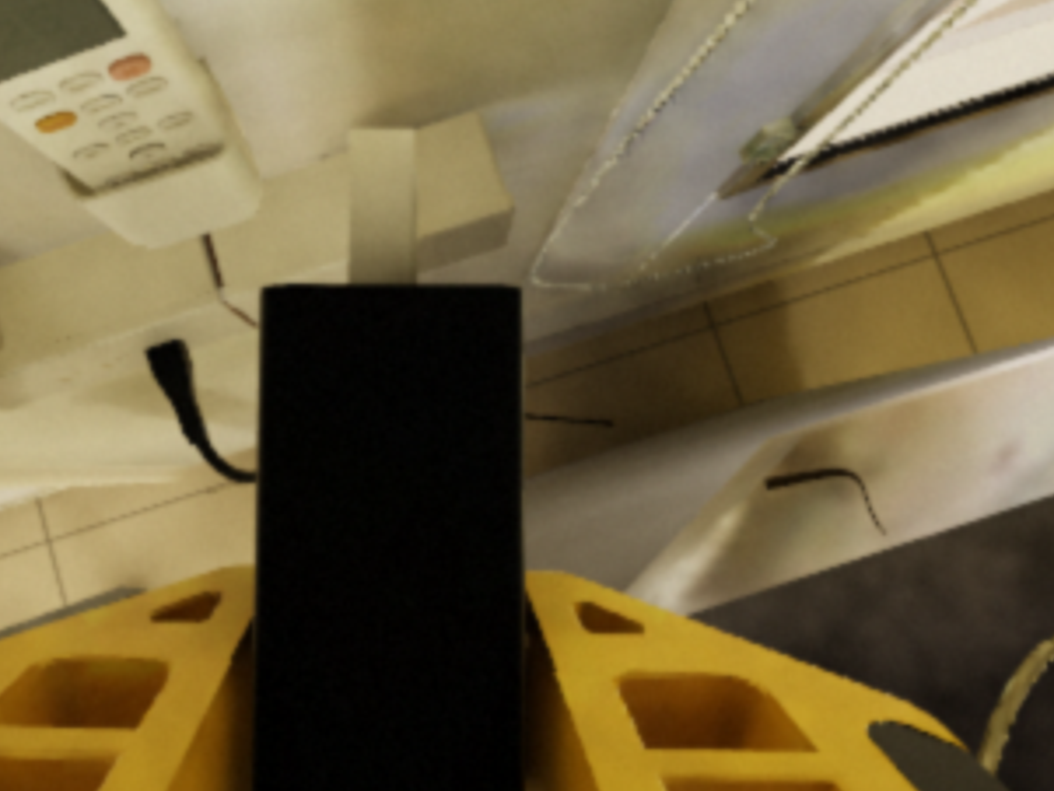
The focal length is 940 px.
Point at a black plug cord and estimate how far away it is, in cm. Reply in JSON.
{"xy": [183, 404], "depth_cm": 40.9}
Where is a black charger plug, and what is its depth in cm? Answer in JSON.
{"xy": [421, 729], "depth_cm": 7.4}
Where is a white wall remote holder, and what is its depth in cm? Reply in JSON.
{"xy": [229, 197], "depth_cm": 30.8}
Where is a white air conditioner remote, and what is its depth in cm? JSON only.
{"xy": [78, 57], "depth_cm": 20.7}
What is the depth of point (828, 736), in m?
0.063
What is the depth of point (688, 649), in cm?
7.5
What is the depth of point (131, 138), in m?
0.252
